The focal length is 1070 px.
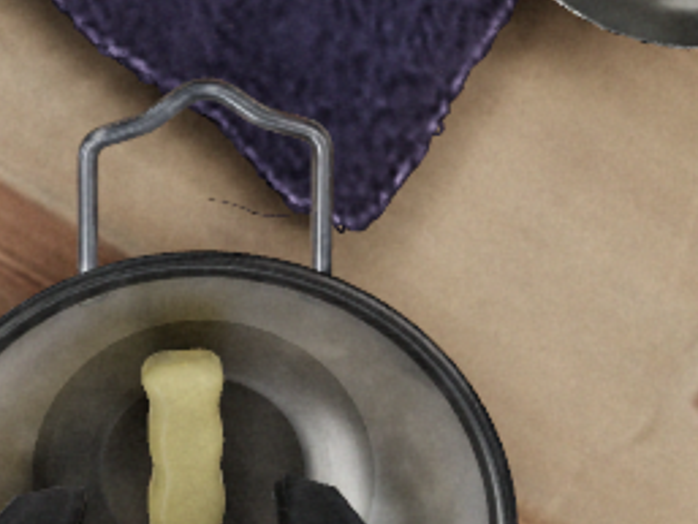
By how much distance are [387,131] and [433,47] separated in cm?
1.5

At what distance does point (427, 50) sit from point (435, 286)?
4.3 centimetres

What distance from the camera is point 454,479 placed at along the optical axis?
17.9cm

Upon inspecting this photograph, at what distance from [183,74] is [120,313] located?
4.1 cm

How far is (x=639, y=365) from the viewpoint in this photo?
200 mm

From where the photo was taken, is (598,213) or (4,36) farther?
(598,213)

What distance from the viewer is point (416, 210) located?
0.187m

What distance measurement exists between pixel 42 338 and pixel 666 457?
0.115 m

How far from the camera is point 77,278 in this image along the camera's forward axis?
151 mm

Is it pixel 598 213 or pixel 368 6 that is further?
pixel 598 213

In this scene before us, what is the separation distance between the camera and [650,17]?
0.165m

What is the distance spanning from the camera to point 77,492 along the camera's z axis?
0.564 ft

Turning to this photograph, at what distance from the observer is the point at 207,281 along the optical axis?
0.169 metres

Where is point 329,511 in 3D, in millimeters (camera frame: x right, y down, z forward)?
(-3, 37, 162)

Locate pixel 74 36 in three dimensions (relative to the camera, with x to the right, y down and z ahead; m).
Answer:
(-0.045, -0.037, 0.172)

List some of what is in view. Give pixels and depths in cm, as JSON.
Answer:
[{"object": "yellow wavy stick", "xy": [177, 500], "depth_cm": 17.8}]

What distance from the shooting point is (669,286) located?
0.197 metres
